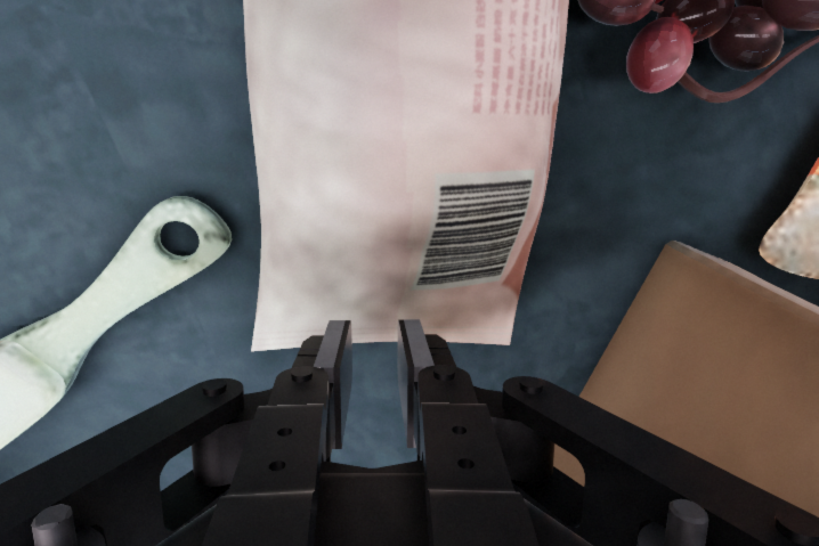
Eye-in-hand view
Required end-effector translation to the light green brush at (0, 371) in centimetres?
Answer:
left: 13.4, then down: 1.5, then forward: 2.4
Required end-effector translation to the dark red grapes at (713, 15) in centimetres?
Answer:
right: 10.0, then up: 10.2, then forward: 1.4
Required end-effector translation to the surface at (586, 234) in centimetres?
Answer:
right: 8.3, then up: 3.0, then forward: 4.7
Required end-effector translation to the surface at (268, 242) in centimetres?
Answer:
left: 3.3, then up: 3.5, then forward: 0.9
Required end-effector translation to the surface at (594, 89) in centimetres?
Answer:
right: 8.0, then up: 8.4, then forward: 4.3
